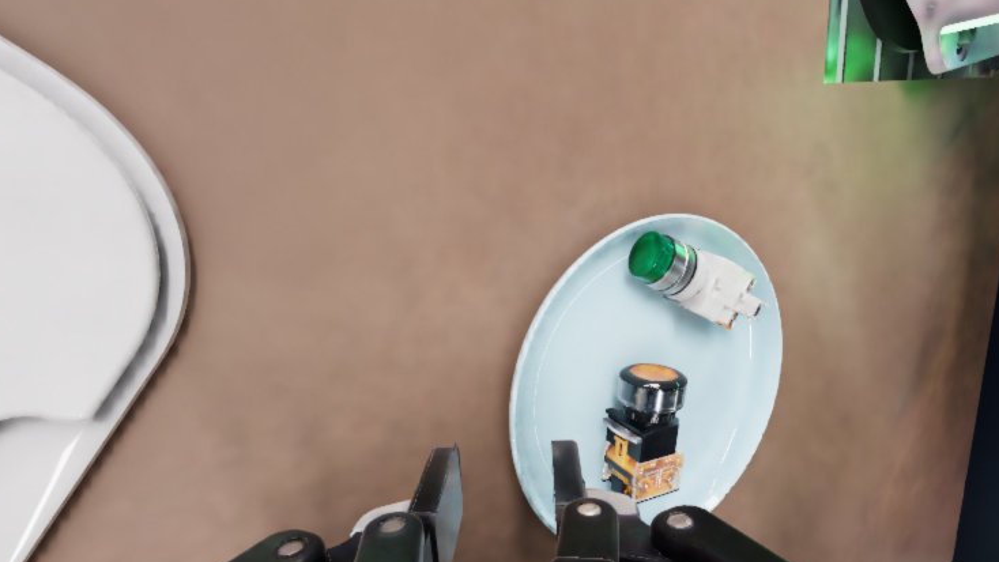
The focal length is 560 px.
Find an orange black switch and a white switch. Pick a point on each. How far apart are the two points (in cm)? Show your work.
Orange black switch: pixel (641, 468), depth ≈ 28.4 cm
White switch: pixel (700, 289), depth ≈ 28.1 cm
Offset in the image plane ≈ 9.5 cm
Depth offset = 28.4 - 28.1 = 0.3 cm
Total distance = sqrt(offset in the image plane^2 + depth offset^2) = sqrt(9.5^2 + 0.3^2) = 9.5 cm
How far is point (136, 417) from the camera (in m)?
0.19
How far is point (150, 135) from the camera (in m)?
0.18
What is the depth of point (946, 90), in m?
0.41
